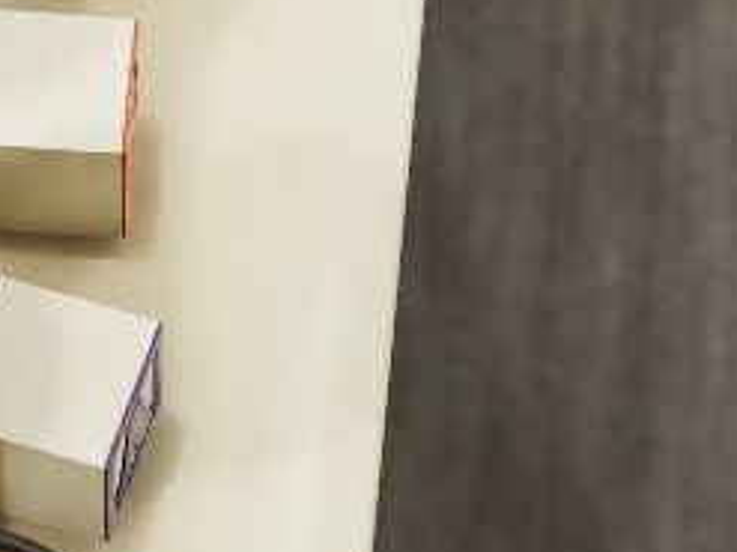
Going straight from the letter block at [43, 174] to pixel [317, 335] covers 5.8 centimeters.
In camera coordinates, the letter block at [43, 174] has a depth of 50.0 centimeters.
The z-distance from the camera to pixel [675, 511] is 144.6 centimeters.
